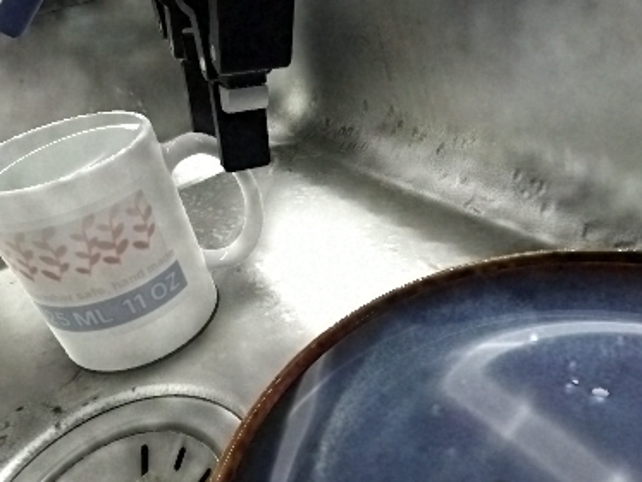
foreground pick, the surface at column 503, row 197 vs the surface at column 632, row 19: the surface at column 632, row 19
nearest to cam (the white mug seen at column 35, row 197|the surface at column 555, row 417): the surface at column 555, row 417
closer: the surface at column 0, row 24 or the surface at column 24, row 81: the surface at column 0, row 24
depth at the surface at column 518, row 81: 283 mm
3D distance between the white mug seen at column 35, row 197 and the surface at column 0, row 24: 68 mm
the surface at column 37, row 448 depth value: 222 mm
